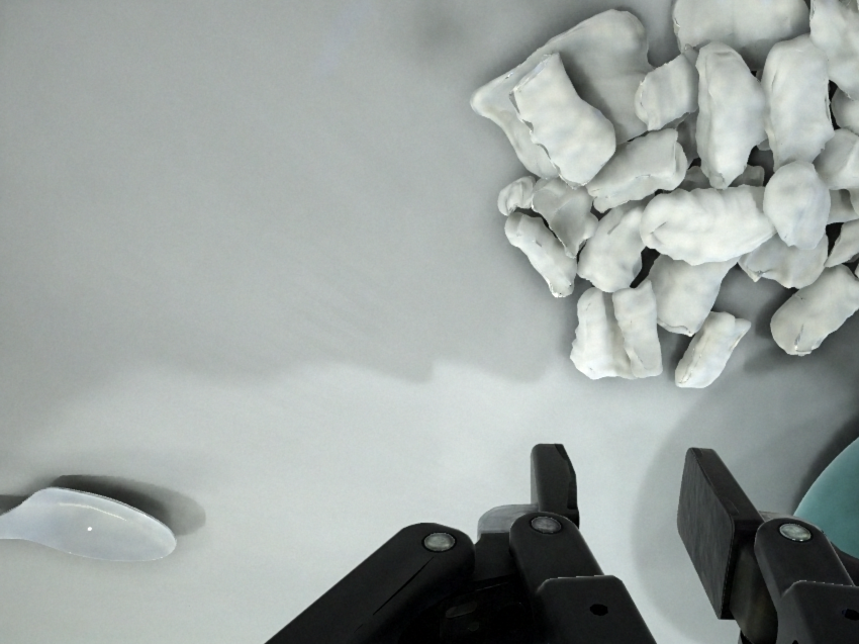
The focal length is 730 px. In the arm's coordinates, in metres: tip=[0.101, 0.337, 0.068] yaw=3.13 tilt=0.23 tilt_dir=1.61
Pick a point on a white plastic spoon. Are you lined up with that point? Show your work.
White plastic spoon: at (64, 523)
Spot straight below the gripper: (591, 368)
Error right in the picture ≈ -0.175 m
Error up in the picture ≈ -0.074 m
Picture right, in the arm's axes = (cos(yaw), sin(yaw)) = (cos(3.13), sin(3.13)) = (-1.000, 0.012)
Picture up, in the arm's axes = (-sin(yaw), cos(yaw)) = (-0.012, -1.000)
Move = error right × picture right + error up × picture up = -0.175 × (-1.000, 0.012) + (-0.074) × (-0.012, -1.000) = (0.176, 0.072) m
Goal = tip + move = (0.101, 0.337) + (0.176, 0.072) = (0.277, 0.409) m
Length of the move = √(0.176² + 0.072²) = 0.190 m
Lined up (within 0.02 m)? 0.190 ≥ 0.02, so no
